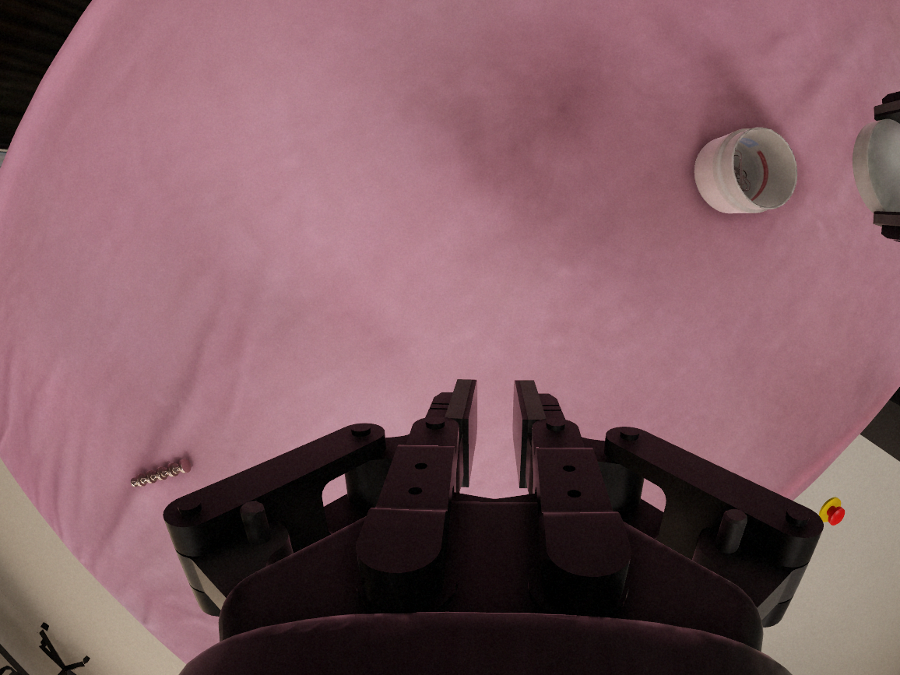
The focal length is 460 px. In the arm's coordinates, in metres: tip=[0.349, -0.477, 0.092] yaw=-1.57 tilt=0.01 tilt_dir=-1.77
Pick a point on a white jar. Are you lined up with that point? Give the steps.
White jar: pixel (759, 143)
Going straight down, the gripper lands at: (494, 332)
Error right in the picture ≈ 0.157 m
Error up in the picture ≈ 0.122 m
Picture right, in the arm's axes = (cos(yaw), sin(yaw)) = (cos(-1.57), sin(-1.57)) = (0.001, -1.000)
Picture up, in the arm's axes = (-sin(yaw), cos(yaw)) = (1.000, 0.001)
Move = error right × picture right + error up × picture up = 0.157 × (0.001, -1.000) + 0.122 × (1.000, 0.001) = (0.122, -0.157) m
Goal = tip + move = (0.349, -0.477) + (0.122, -0.157) = (0.471, -0.634) m
Length of the move = √(0.122² + (-0.157)²) = 0.199 m
Lined up (within 0.02 m)? 0.199 ≥ 0.02, so no
